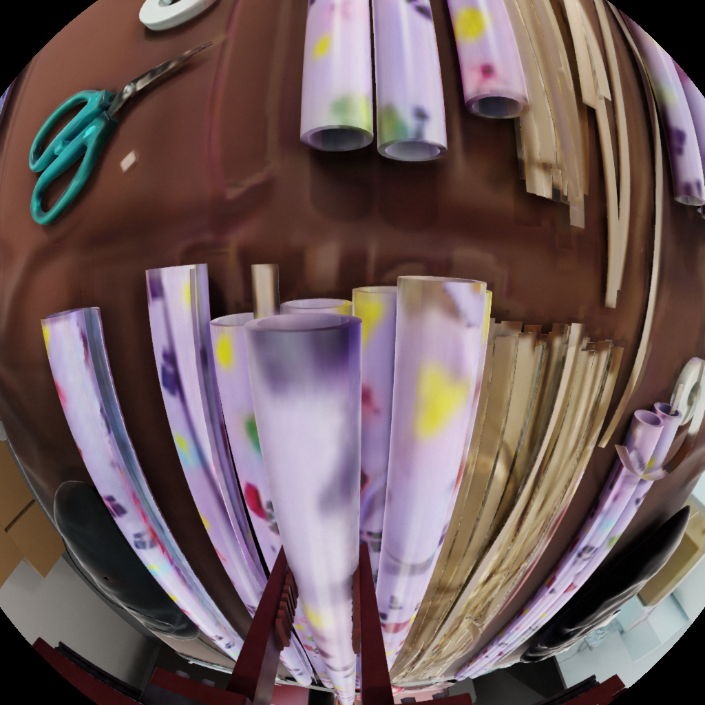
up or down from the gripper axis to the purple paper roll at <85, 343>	Up
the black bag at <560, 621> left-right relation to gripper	Right
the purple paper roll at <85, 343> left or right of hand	Left
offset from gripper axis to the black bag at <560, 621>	30.9 cm to the right, then 30.5 cm down
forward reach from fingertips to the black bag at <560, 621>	7.7 cm
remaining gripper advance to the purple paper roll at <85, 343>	2.9 cm
